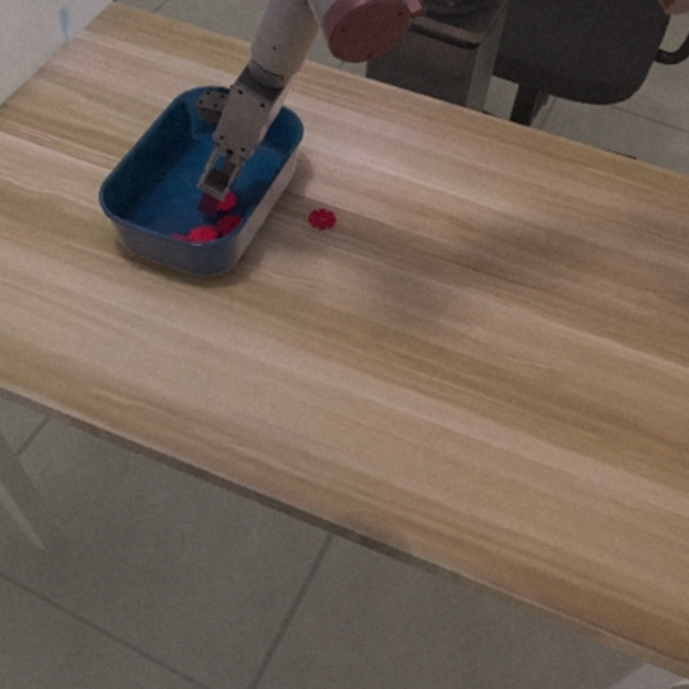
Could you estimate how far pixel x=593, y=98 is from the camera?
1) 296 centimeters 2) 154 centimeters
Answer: 2
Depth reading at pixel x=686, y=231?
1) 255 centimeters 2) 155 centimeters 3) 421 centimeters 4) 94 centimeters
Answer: 4
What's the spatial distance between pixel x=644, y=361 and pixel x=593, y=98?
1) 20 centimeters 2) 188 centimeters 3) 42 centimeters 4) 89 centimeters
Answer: 4
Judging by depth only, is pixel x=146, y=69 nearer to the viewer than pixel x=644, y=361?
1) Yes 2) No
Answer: 2
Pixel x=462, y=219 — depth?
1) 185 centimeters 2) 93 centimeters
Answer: 2
